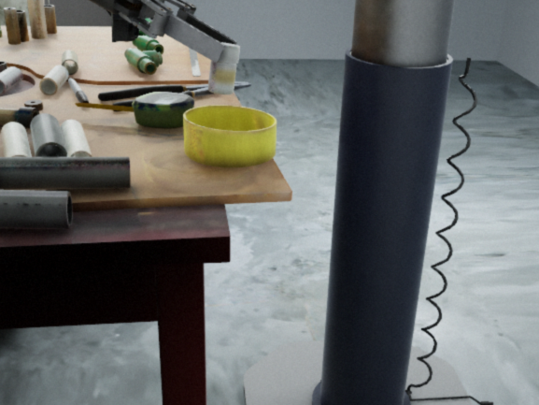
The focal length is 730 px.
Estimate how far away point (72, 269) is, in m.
0.73
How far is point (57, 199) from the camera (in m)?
0.69
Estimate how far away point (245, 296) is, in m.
2.01
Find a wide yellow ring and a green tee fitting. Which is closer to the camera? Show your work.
Wide yellow ring: at (221, 144), depth ≈ 82.4 cm
Green tee fitting: at (152, 62), depth ≈ 112.7 cm
Comparison: 82.4 < 112.7
Closer to the camera: wide yellow ring
